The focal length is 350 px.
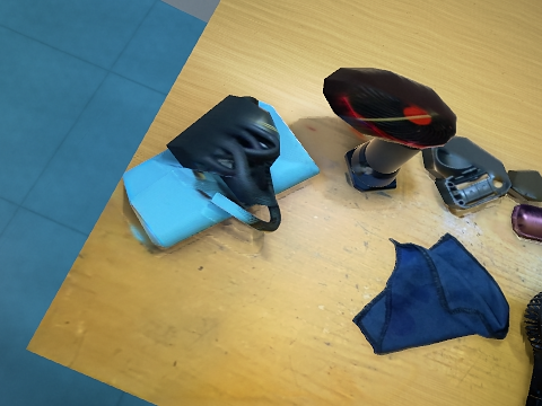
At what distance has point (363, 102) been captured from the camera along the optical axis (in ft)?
0.91

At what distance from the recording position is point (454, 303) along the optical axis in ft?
1.10

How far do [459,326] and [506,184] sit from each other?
153 mm

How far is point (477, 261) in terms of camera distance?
0.35 meters

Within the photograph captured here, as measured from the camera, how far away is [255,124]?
308 mm

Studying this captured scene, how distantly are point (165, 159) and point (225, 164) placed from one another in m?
0.07

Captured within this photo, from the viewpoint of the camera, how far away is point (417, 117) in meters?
0.27

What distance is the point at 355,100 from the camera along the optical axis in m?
0.28

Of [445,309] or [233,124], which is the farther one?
[445,309]

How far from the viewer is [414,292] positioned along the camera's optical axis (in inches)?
13.17

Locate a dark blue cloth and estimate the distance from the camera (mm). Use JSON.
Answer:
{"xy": [453, 282], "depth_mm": 341}

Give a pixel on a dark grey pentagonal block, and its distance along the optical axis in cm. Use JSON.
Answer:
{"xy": [527, 186], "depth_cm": 36.8}

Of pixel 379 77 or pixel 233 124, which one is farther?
pixel 233 124

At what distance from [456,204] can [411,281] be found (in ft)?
0.30

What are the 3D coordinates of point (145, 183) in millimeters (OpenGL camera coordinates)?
(-119, 19, -325)

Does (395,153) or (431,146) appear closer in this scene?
(431,146)

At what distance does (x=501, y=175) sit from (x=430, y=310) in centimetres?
16.0

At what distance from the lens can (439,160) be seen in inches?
14.32

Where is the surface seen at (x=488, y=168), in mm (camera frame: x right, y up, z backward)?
(222, 36, -366)
